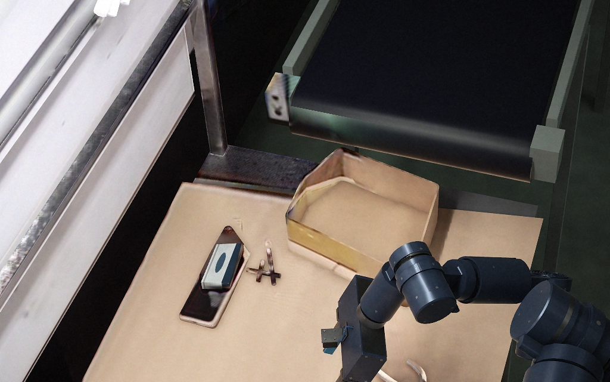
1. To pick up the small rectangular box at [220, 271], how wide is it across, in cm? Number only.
5
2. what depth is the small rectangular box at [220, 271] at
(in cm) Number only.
232
